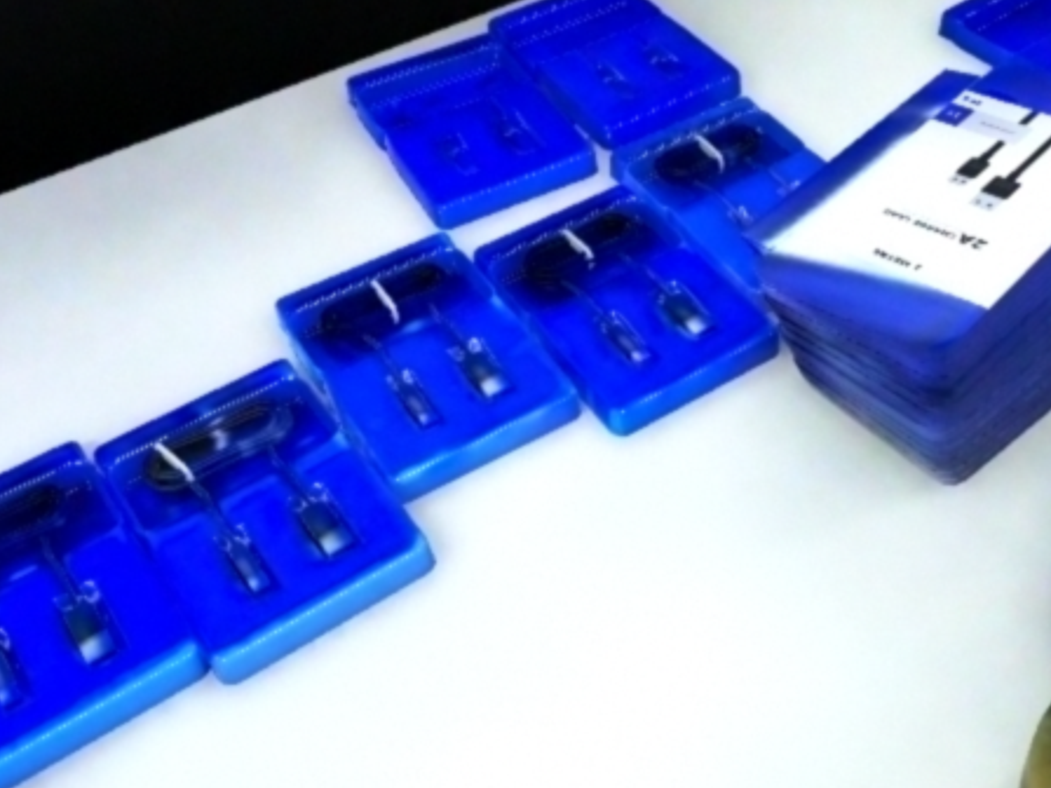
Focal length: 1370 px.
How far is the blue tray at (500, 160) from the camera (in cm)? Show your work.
Physical size ≈ 10.1 cm
Opposite edges: (389, 157), (548, 98)
Size in the image = √((548 − 389)² + (157 − 98)²) = 170 px
Distance from the camera = focal length × physical size ÷ size in the image = 1370 × 10.1 ÷ 170 = 81.4 cm
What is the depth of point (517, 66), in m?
0.855
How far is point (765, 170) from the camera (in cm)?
78.2
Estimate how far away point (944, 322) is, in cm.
57.5
